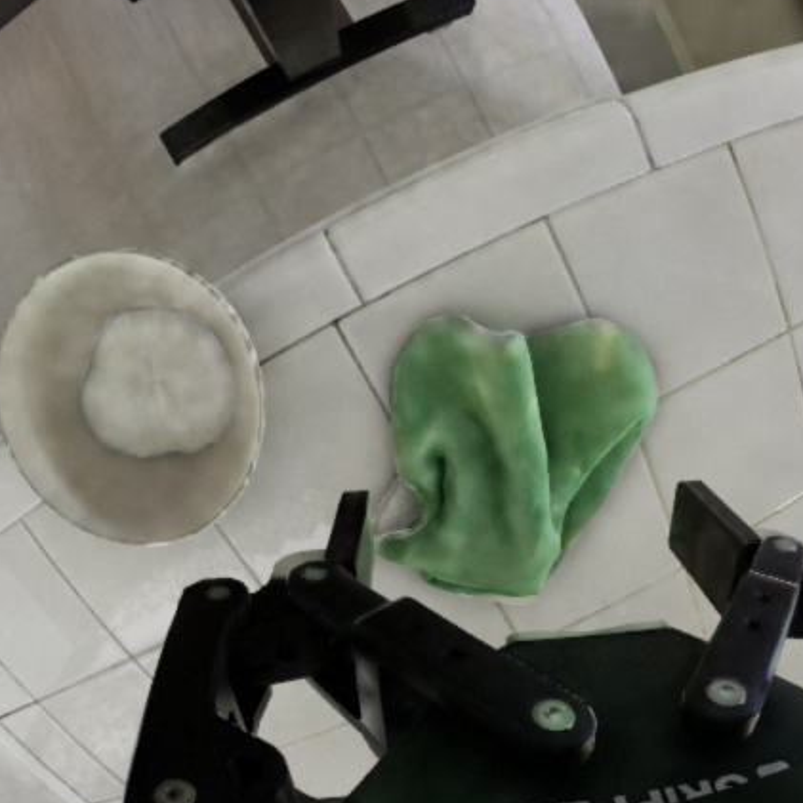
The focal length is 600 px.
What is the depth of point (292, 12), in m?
0.596
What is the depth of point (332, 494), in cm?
30.7
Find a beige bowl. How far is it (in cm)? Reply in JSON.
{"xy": [111, 401], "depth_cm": 25.4}
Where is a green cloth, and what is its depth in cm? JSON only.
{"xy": [508, 441], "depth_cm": 26.7}
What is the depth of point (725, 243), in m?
0.282
